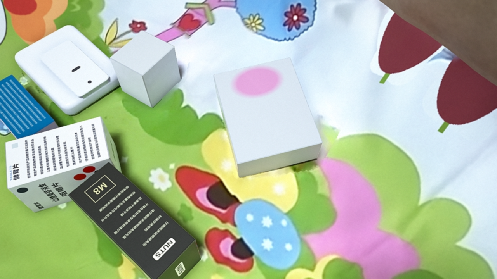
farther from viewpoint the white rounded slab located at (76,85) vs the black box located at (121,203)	white rounded slab
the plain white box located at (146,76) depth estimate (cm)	31.6
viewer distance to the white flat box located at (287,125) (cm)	29.3
